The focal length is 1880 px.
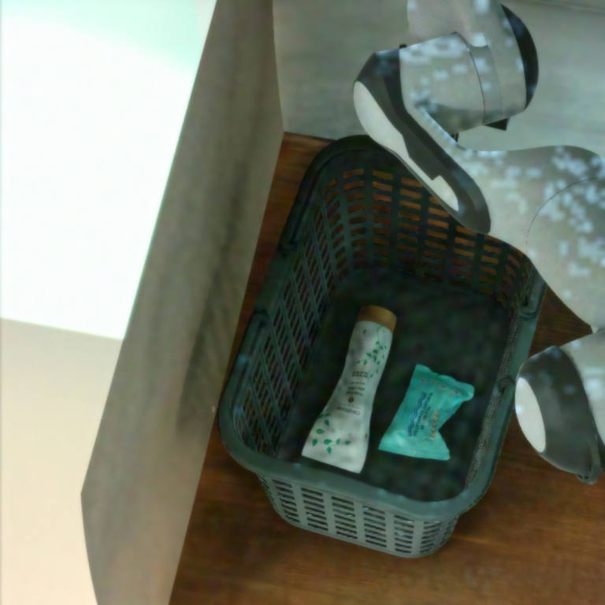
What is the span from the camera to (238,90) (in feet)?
6.940

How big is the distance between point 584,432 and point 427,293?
31.04 inches

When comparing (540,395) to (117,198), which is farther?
(117,198)

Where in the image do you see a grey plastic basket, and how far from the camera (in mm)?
(431, 310), 2353 mm

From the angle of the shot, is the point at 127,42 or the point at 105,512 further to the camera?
the point at 127,42

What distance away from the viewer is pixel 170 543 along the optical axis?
2172 mm

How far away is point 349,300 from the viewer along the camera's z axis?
2363 millimetres

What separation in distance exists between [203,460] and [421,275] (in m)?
0.356

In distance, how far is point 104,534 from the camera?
1.756m

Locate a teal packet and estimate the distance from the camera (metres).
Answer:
[424,399], 2.254 metres

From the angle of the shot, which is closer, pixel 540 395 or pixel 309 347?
pixel 540 395

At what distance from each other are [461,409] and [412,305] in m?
0.154

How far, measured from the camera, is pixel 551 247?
1633mm

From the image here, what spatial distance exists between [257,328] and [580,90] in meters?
0.529

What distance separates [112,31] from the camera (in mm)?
2398

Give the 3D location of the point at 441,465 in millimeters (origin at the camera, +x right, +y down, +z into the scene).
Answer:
(167, 196, 2255)

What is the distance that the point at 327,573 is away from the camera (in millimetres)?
2226

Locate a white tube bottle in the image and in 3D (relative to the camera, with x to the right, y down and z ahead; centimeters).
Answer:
(344,418), at (5.0, 13.9, 225.4)

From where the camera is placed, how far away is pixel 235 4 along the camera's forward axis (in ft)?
6.382

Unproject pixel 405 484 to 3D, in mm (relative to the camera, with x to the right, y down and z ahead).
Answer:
(123, 217, 2245)
